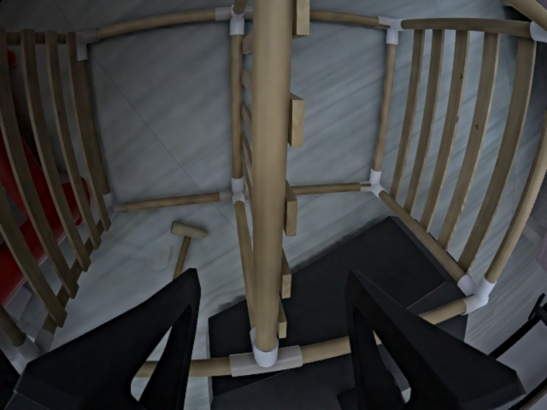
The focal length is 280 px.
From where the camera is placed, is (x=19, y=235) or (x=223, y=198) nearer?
(x=19, y=235)

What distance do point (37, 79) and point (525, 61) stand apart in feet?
1.778

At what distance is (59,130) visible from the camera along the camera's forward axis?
0.276 meters

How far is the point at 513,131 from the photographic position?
0.222 meters

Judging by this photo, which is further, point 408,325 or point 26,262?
point 26,262

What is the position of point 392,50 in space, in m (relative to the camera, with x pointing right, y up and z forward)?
(0.212, 0.274, 0.408)

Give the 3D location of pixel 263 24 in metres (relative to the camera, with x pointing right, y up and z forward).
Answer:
(-0.004, 0.075, 0.098)

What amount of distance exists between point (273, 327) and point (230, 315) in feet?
1.444

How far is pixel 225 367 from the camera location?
0.220 metres

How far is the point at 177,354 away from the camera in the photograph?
0.280 ft

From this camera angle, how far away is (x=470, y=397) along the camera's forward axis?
3.3cm

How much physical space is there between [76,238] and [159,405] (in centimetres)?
33.5

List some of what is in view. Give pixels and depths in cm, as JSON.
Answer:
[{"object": "wooden slat shelf rack", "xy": [272, 32], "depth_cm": 9.9}, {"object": "light wooden mallet", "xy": [188, 230], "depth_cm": 51.6}]

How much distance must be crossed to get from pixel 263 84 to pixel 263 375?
0.488 meters

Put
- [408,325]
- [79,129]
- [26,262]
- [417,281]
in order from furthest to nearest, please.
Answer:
[417,281]
[79,129]
[26,262]
[408,325]

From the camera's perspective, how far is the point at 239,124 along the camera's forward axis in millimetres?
437

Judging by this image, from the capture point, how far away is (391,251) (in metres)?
0.496

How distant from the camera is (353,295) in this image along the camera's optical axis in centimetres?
9.8
